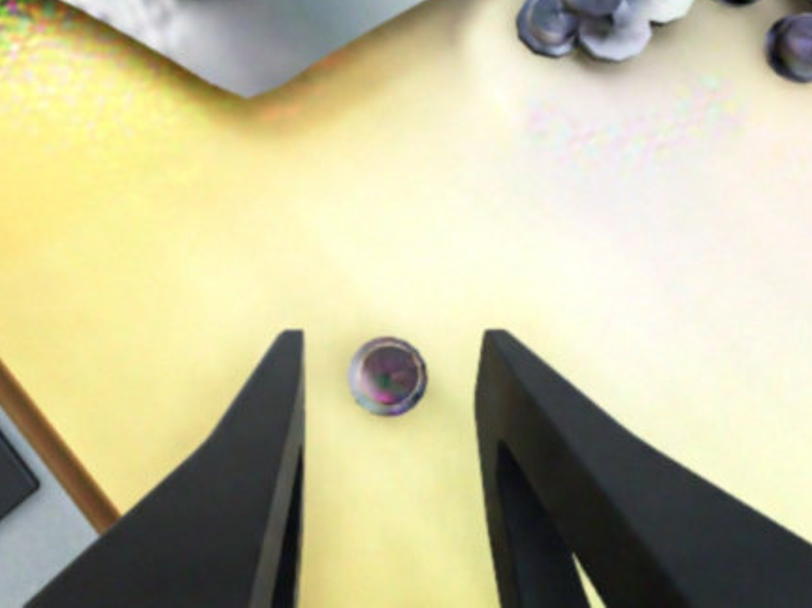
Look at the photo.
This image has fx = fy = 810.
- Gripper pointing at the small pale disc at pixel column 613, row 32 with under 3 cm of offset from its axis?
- no
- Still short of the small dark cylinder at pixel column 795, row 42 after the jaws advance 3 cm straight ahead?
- yes
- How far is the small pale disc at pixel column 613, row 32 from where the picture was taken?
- Around 14.2 cm.
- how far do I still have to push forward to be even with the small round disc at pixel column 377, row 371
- Something like 1.2 cm.
